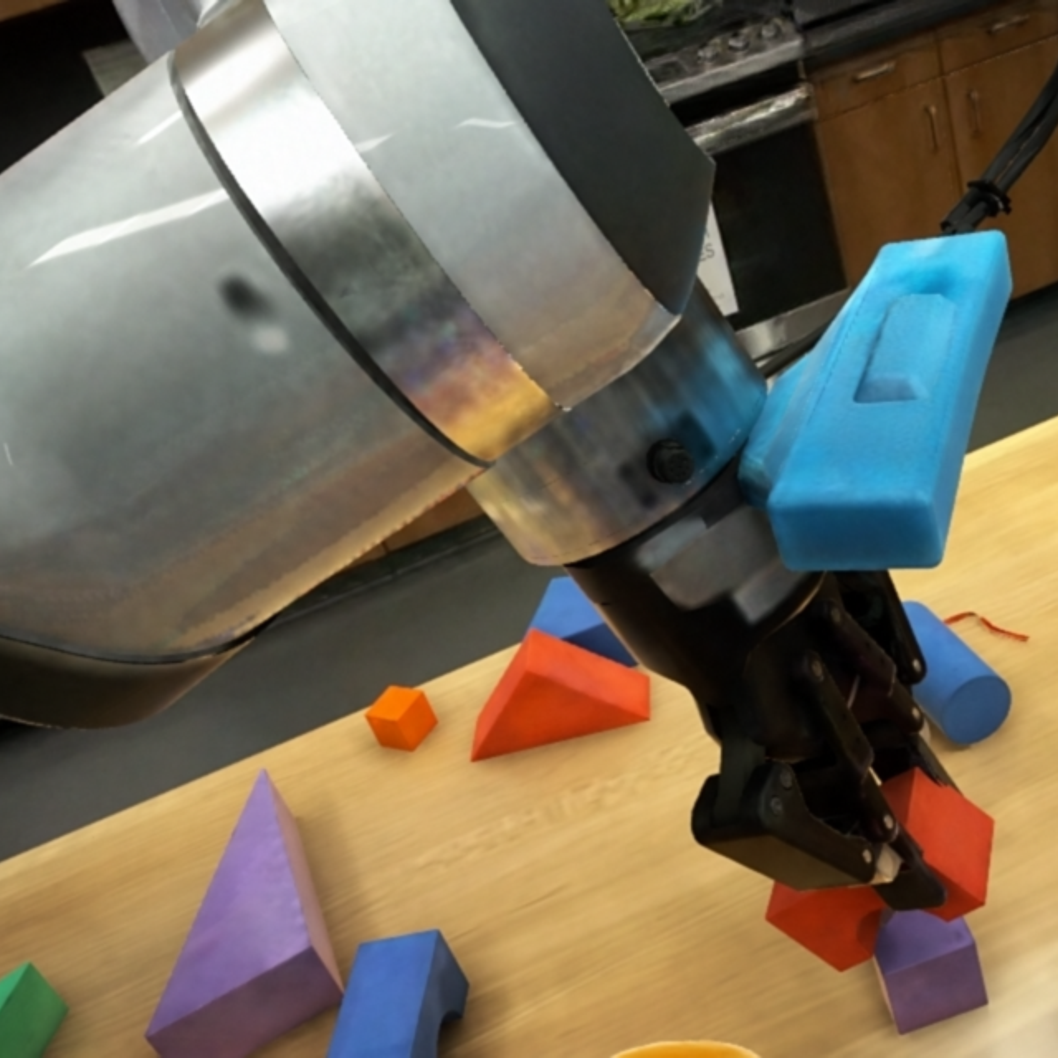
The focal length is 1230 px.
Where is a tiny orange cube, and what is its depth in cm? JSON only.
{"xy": [410, 723], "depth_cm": 70.1}
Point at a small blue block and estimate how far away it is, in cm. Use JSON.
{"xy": [376, 996], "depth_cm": 50.8}
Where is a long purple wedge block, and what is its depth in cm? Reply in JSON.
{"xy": [245, 923], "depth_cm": 56.4}
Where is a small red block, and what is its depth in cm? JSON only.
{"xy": [928, 805], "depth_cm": 41.5}
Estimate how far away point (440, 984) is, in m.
0.52
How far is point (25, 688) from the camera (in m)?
0.22
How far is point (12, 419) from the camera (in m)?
0.20
